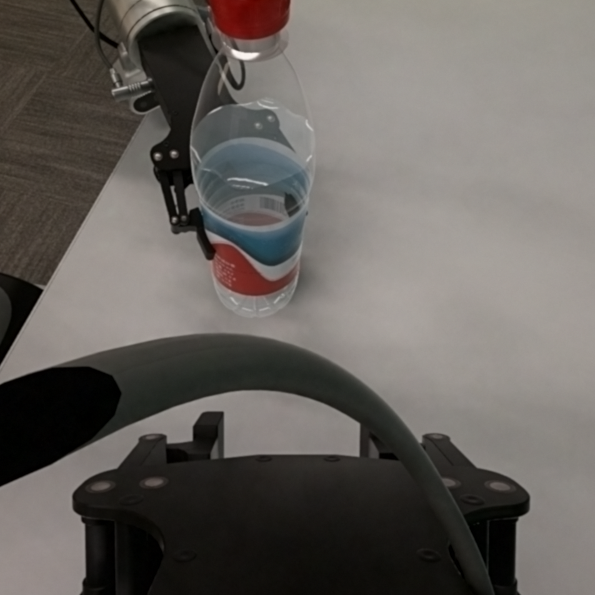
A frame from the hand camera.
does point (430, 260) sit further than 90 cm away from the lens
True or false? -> false
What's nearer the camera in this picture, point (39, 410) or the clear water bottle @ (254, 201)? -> point (39, 410)
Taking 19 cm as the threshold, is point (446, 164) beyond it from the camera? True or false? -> true
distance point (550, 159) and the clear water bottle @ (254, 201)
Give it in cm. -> approx. 35.9 cm
